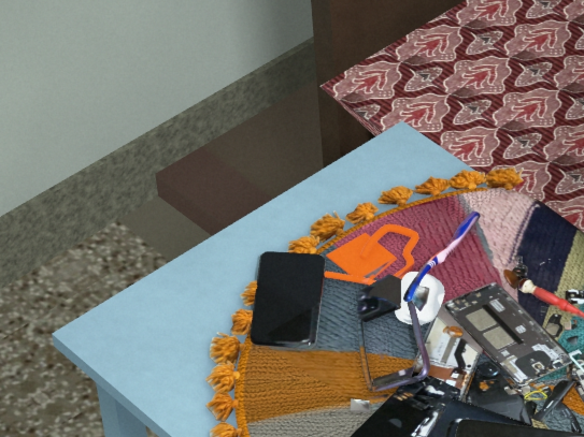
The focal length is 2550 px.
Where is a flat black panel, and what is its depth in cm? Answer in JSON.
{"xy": [387, 435], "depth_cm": 270.1}
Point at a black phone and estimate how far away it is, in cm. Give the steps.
Pixel: (278, 320)
Edges: (255, 295), (321, 303)
Size in pixels = √((321 − 255)² + (303 − 295)²) = 66 px
Real size ≈ 7.6 cm
Depth = focal length × real size ÷ size in pixels = 2550 × 7.6 ÷ 66 = 293.6 cm
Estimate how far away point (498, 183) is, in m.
2.977
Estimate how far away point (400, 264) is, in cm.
289.3
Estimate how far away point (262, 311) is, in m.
2.839
